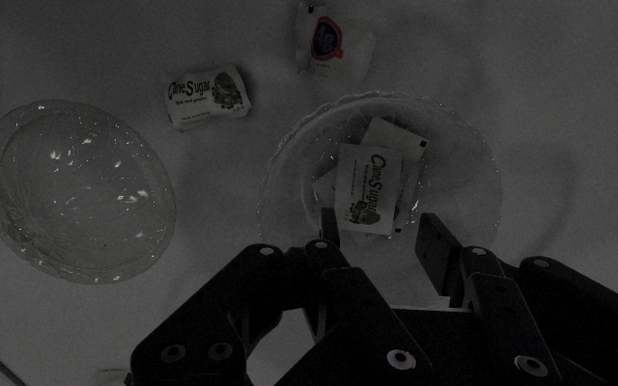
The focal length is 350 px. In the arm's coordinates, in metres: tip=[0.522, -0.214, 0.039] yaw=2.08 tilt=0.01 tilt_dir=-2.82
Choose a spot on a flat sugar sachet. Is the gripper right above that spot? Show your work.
Flat sugar sachet: at (386, 139)
Spot straight below the gripper: (362, 198)
Error right in the image ≈ 0.010 m
Error up in the image ≈ 0.037 m
Image right, in the arm's axes = (cos(yaw), sin(yaw)) = (cos(2.08), sin(2.08)) = (-0.487, 0.873)
Image up, in the arm's axes = (-sin(yaw), cos(yaw)) = (-0.873, -0.487)
Move = error right * image right + error up * image up = 0.010 * (-0.487, 0.873) + 0.037 * (-0.873, -0.487) = (-0.037, -0.009) m
Goal = tip + move = (0.522, -0.214) + (-0.037, -0.009) = (0.485, -0.223) m
Distance to move = sqrt((-0.037)^2 + (-0.009)^2) = 0.038 m
Lined up (within 0.02 m)? 0.038 >= 0.02, so no
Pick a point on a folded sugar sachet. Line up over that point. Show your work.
Folded sugar sachet: at (339, 49)
Spot straight below the gripper: (362, 198)
Error right in the image ≈ -0.019 m
Error up in the image ≈ 0.083 m
Image right, in the arm's axes = (cos(yaw), sin(yaw)) = (cos(2.08), sin(2.08)) = (-0.487, 0.873)
Image up, in the arm's axes = (-sin(yaw), cos(yaw)) = (-0.873, -0.487)
Move = error right * image right + error up * image up = -0.019 * (-0.487, 0.873) + 0.083 * (-0.873, -0.487) = (-0.063, -0.057) m
Goal = tip + move = (0.522, -0.214) + (-0.063, -0.057) = (0.459, -0.271) m
Distance to move = sqrt((-0.063)^2 + (-0.057)^2) = 0.085 m
Lined up before moving (within 0.02 m)? 0.085 >= 0.02, so no
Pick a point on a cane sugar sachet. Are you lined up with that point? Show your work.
Cane sugar sachet: at (184, 91)
Spot straight below the gripper: (362, 198)
Error right in the image ≈ -0.106 m
Error up in the image ≈ 0.056 m
Image right, in the arm's axes = (cos(yaw), sin(yaw)) = (cos(2.08), sin(2.08)) = (-0.487, 0.873)
Image up, in the arm's axes = (-sin(yaw), cos(yaw)) = (-0.873, -0.487)
Move = error right * image right + error up * image up = -0.106 * (-0.487, 0.873) + 0.056 * (-0.873, -0.487) = (0.003, -0.120) m
Goal = tip + move = (0.522, -0.214) + (0.003, -0.120) = (0.525, -0.334) m
Distance to move = sqrt(0.003^2 + (-0.120)^2) = 0.120 m
Lined up (within 0.02 m)? 0.120 >= 0.02, so no
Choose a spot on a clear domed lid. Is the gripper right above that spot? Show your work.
Clear domed lid: at (75, 228)
Spot straight below the gripper: (362, 198)
Error right in the image ≈ -0.166 m
Error up in the image ≈ -0.022 m
Image right, in the arm's axes = (cos(yaw), sin(yaw)) = (cos(2.08), sin(2.08)) = (-0.487, 0.873)
Image up, in the arm's axes = (-sin(yaw), cos(yaw)) = (-0.873, -0.487)
Move = error right * image right + error up * image up = -0.166 * (-0.487, 0.873) + (-0.022) * (-0.873, -0.487) = (0.100, -0.134) m
Goal = tip + move = (0.522, -0.214) + (0.100, -0.134) = (0.622, -0.348) m
Distance to move = sqrt(0.100^2 + (-0.134)^2) = 0.167 m
Lined up (within 0.02 m)? 0.167 >= 0.02, so no
